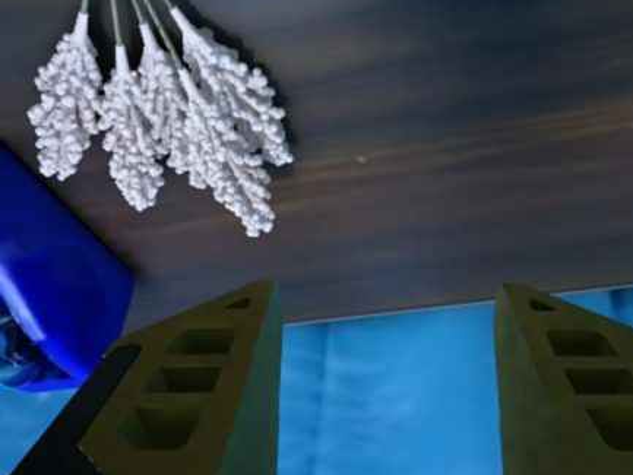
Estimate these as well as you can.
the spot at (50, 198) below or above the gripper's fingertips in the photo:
Above
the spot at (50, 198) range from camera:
0.330m
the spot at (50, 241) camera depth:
0.327m
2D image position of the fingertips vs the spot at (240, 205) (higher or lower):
Lower
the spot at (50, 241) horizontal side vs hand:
Left
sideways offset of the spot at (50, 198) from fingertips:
0.172m left
